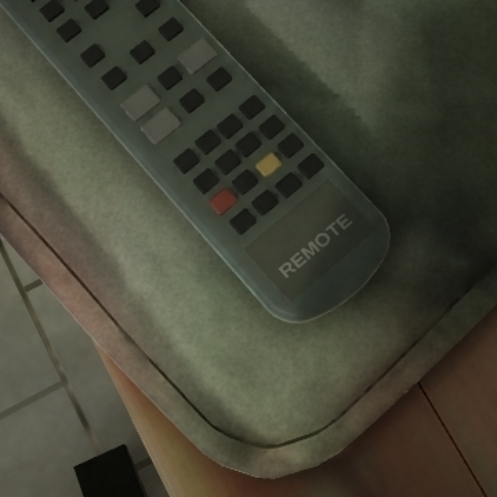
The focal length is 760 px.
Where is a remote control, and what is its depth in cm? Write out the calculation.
Pixel: (191, 152)
Edges: (147, 172), (253, 78)
Size in pixels = √((253 − 147)² + (172 − 78)²) = 142 px
Real size ≈ 4.5 cm
Depth = focal length × real size ÷ size in pixels = 760 × 4.5 ÷ 142 = 24.1 cm
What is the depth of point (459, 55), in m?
0.26
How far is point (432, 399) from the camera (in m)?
0.24
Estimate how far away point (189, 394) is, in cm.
24.0
